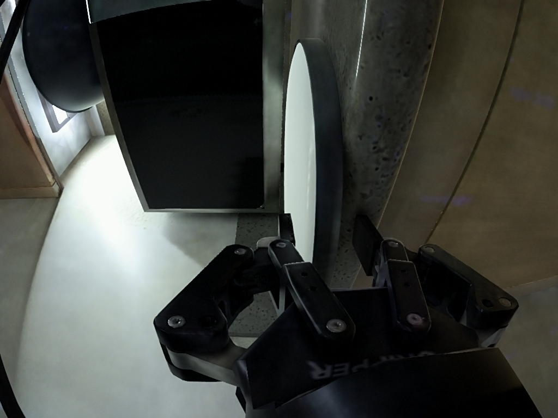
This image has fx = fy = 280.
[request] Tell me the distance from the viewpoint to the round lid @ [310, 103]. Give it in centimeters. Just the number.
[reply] 16
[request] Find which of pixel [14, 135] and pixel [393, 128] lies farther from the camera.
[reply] pixel [14, 135]
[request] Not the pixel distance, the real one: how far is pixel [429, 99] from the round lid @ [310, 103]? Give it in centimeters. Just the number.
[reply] 8
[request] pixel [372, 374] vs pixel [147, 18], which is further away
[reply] pixel [147, 18]
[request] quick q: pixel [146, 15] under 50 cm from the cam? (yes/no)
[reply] Yes.
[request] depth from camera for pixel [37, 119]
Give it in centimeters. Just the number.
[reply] 50
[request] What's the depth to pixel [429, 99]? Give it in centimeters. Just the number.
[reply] 15
